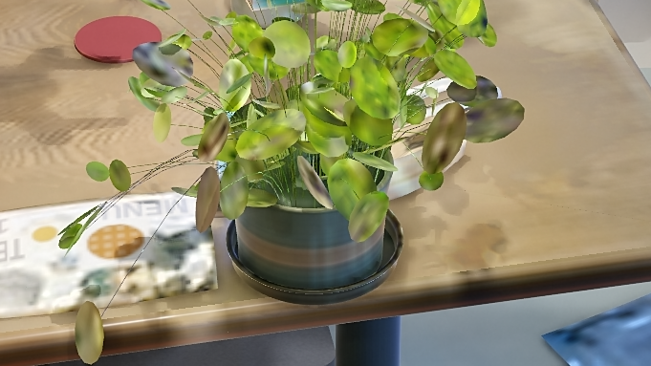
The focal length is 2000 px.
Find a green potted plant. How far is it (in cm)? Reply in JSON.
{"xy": [293, 220], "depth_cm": 165.1}
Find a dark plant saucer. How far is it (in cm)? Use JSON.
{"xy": [350, 290], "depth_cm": 169.9}
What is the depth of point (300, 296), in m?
1.69
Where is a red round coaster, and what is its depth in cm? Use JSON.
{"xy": [110, 40], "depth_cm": 206.6}
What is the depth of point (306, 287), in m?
1.69
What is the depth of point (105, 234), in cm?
178.2
